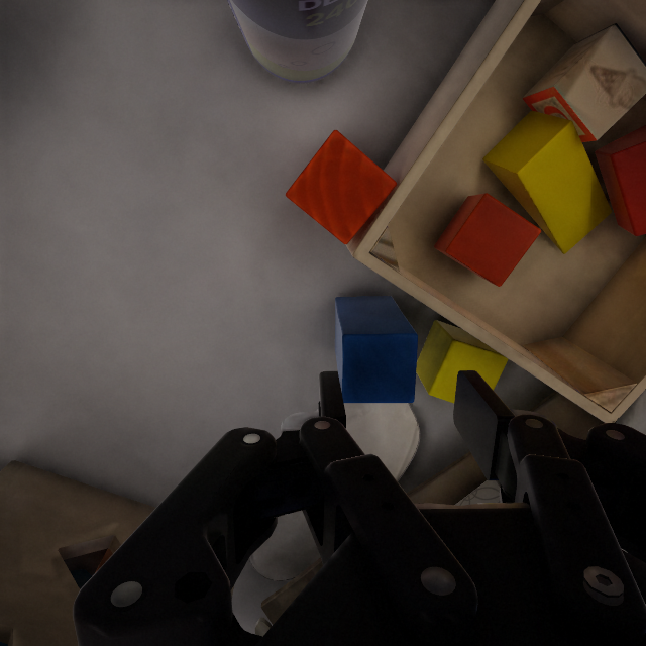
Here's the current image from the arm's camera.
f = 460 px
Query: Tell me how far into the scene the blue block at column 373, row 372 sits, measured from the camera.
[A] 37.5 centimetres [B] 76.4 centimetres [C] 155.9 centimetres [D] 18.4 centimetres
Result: D
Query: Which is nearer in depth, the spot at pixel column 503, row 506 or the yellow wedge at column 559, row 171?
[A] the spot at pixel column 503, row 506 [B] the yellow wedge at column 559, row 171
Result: A
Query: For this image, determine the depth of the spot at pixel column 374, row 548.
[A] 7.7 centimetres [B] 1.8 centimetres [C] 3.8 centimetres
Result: A
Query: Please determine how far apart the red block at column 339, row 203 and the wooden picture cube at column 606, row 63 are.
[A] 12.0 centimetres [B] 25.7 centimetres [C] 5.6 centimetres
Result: A
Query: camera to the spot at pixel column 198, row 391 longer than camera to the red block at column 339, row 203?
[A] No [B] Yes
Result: B
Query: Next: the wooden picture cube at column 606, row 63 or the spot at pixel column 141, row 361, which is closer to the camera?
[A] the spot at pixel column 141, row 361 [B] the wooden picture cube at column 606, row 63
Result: B
